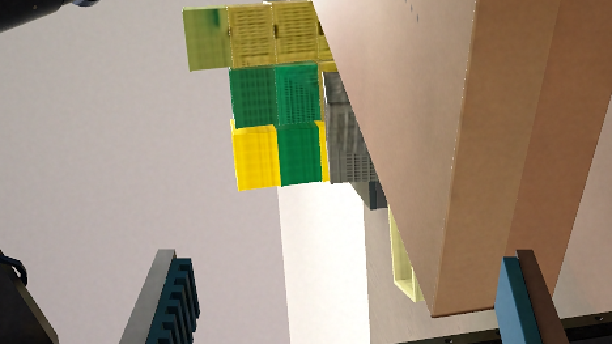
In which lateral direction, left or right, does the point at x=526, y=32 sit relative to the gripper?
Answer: Right.
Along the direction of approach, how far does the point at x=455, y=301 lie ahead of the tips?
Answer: 17.0 cm.
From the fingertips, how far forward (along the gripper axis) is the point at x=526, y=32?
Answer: 16.4 cm.
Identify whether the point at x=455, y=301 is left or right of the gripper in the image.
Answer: Right.
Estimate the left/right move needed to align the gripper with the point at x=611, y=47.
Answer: Right 11.6 cm.
